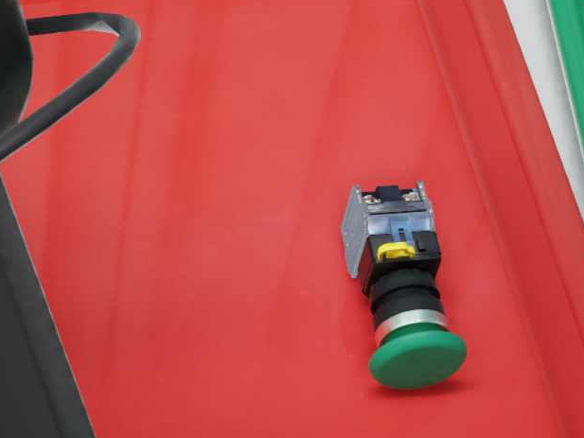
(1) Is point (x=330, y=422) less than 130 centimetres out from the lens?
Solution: Yes
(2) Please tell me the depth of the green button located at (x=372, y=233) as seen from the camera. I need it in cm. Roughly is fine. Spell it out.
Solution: Seventy-seven centimetres
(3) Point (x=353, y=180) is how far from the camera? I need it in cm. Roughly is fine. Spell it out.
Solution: Eighty-two centimetres
